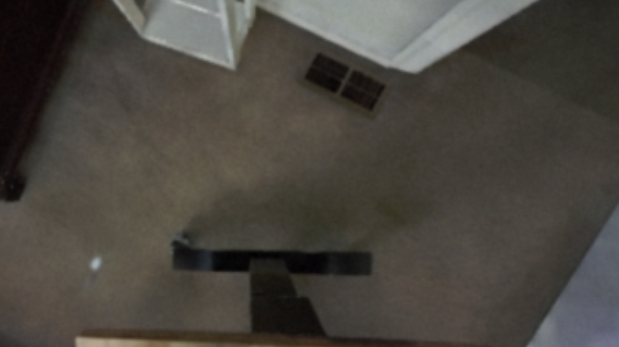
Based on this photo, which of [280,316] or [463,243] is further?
[463,243]

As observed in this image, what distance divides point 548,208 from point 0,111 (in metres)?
1.708

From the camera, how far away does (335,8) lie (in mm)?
1081

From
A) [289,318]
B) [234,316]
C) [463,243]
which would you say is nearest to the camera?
[289,318]

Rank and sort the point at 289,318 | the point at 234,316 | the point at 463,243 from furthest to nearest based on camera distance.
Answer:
the point at 463,243 → the point at 234,316 → the point at 289,318

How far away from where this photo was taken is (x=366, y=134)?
1262 millimetres

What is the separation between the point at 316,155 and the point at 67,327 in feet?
3.652

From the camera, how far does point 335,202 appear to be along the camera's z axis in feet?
4.090

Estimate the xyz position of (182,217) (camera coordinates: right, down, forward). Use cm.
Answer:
(-45.7, 15.8, 116.5)

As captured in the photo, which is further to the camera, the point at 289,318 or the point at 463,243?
the point at 463,243

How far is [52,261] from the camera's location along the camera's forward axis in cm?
108.5

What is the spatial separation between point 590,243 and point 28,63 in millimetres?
1820

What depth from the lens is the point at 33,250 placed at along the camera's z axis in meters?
1.074

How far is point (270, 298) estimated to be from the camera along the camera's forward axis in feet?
2.350

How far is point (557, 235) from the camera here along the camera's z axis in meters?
1.354

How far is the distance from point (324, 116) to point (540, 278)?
86.8cm

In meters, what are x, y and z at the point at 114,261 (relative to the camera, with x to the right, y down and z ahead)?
(-0.711, 0.321, 1.124)

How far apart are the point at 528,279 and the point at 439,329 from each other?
31.3 centimetres

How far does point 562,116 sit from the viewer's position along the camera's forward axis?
1.352 meters

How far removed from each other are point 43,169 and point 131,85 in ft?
1.463

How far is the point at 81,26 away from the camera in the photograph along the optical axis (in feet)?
3.651

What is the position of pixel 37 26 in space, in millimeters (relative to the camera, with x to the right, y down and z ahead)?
(-788, -426, 905)
